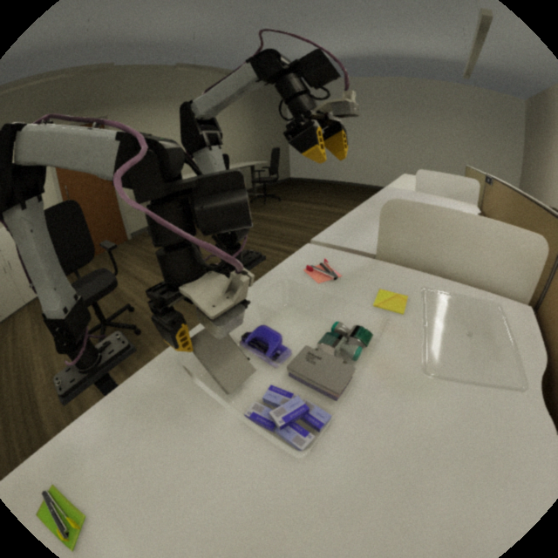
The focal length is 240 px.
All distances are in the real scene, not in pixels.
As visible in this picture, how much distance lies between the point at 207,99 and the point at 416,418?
739 mm

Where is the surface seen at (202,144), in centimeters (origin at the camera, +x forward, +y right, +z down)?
(49.5, -17.9, -31.6)

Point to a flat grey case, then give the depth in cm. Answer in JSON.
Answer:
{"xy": [216, 355], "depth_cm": 33.1}

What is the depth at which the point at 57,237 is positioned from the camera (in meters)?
1.32

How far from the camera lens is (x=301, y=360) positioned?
1.269ft

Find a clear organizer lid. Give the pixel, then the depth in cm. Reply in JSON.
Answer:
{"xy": [459, 348], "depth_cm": 39.2}

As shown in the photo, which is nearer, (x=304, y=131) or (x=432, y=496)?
(x=432, y=496)

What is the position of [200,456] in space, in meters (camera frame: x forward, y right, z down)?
(0.270, -0.112, 0.251)

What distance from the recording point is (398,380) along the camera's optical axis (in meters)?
0.36

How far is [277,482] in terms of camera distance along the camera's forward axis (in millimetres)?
240

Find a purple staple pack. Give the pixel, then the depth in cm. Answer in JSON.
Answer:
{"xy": [280, 417], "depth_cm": 29.9}

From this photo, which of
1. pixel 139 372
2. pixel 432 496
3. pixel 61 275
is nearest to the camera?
pixel 432 496

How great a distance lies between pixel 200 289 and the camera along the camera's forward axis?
25.9 centimetres

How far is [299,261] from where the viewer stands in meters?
0.74

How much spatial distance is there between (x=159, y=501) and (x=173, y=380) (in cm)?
22.1

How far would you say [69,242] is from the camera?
140.6 centimetres

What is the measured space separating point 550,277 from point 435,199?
4.185ft

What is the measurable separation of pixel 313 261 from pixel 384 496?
0.63 metres

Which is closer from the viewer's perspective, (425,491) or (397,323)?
(425,491)

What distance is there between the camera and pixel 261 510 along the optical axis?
20.5 cm
